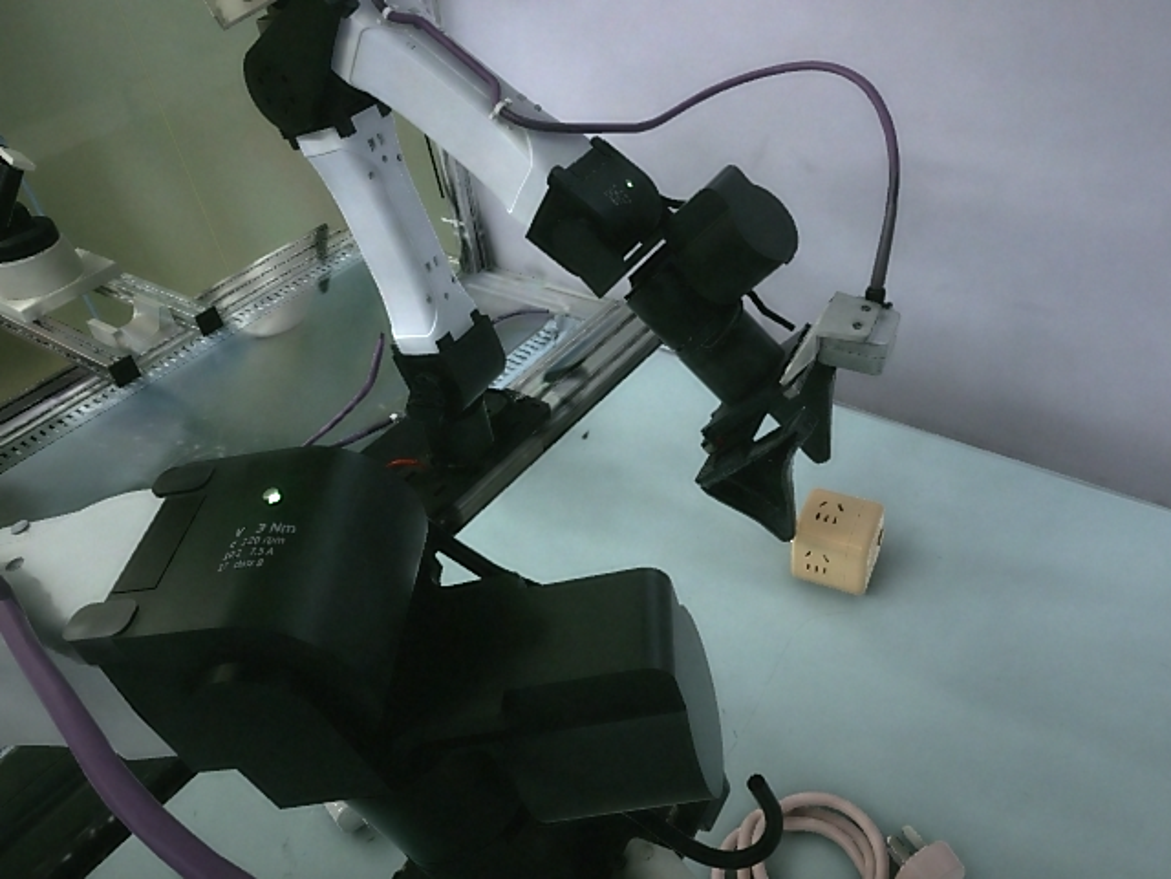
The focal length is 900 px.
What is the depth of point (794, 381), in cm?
58.8
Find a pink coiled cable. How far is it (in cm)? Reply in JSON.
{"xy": [873, 856], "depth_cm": 53.3}
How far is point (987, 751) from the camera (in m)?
0.589
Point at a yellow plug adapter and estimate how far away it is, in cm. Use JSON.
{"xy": [822, 550], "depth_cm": 68.1}
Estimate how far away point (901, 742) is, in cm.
60.1
